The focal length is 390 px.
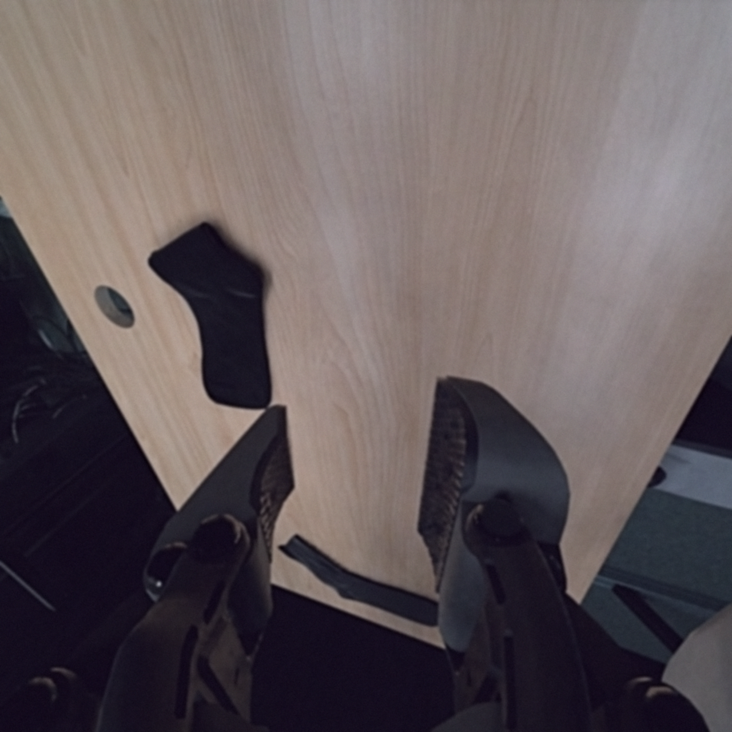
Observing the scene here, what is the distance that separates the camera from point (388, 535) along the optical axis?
18.87 inches

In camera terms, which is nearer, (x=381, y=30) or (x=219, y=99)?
(x=381, y=30)

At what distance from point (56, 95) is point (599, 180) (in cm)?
38.0

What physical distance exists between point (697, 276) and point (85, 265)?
49.8 centimetres

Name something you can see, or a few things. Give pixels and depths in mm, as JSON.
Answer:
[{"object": "black sock", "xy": [231, 343], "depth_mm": 374}]

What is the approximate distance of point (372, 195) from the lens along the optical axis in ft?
0.830

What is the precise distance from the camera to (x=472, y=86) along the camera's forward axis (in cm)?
20.4

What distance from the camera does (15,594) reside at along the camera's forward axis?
4.356 feet

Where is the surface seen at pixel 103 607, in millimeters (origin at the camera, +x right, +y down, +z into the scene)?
(-978, 899, 1453)

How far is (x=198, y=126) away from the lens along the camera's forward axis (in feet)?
0.877

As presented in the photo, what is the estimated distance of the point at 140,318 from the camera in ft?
1.334

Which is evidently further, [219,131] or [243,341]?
[243,341]

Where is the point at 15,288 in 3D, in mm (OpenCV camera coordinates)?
(-1364, -301, 1519)

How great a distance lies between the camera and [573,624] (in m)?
0.070

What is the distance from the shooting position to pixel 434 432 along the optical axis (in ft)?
0.312

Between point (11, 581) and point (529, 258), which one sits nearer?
point (529, 258)

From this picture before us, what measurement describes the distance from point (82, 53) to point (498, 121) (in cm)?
28.2

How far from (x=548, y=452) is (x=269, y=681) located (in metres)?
1.640
